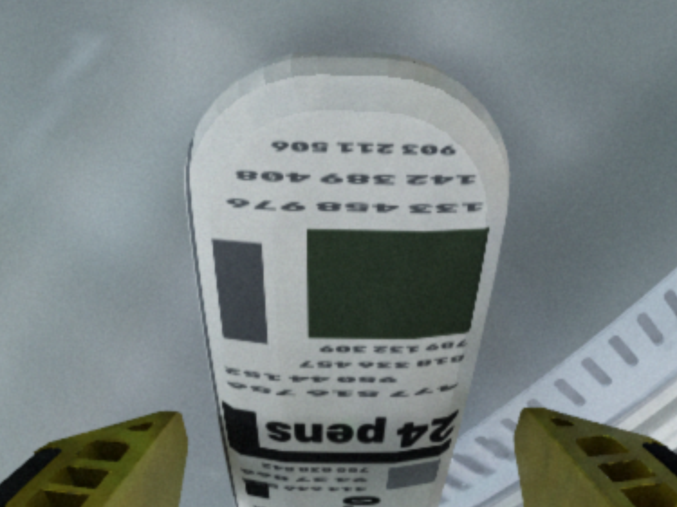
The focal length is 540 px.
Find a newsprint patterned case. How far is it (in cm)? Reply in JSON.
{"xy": [325, 262], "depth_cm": 9.4}
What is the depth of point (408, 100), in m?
0.08
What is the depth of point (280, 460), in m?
0.12
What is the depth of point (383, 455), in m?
0.12
